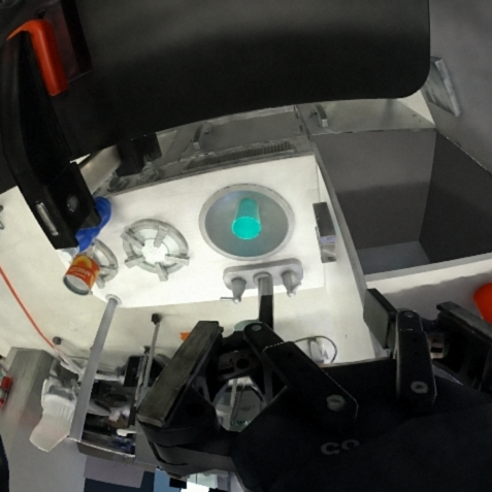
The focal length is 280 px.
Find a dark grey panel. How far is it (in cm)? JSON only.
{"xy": [259, 134], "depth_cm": 50.6}
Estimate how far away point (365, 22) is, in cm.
8.7
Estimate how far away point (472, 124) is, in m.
0.282
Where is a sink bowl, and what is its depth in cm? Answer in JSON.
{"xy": [214, 225], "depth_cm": 50.6}
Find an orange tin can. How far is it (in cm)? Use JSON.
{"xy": [92, 270], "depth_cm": 47.6}
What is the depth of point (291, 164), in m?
0.404
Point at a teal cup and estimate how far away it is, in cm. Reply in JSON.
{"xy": [248, 221], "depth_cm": 51.9}
